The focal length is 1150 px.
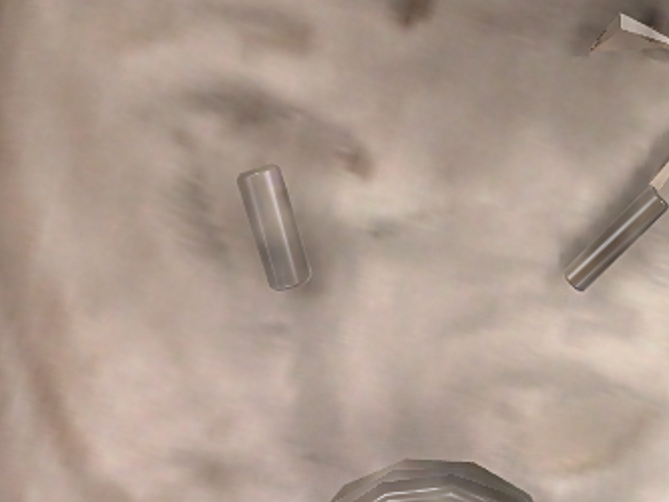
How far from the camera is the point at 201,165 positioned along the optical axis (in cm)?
11.2

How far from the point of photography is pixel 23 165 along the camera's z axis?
0.11m

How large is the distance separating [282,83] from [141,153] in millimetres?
15

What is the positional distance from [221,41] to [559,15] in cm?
3.3

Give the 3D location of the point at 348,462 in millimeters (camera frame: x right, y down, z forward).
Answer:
(2, 23, 121)

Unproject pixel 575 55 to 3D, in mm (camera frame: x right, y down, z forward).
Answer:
(24, -19, 113)

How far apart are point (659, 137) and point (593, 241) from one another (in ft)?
0.04

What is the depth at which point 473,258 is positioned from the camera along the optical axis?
11.8 centimetres

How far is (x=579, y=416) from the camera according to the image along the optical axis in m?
0.12

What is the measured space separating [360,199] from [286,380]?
0.067ft

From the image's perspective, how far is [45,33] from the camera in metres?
0.11

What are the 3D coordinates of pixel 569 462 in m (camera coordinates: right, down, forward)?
(0.025, 0.023, 0.122)

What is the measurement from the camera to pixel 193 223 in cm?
11.3

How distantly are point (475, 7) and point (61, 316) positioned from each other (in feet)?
0.17

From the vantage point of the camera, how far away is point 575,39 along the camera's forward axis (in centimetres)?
11.3

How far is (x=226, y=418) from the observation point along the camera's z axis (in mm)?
118

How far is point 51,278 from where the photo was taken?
0.11 metres
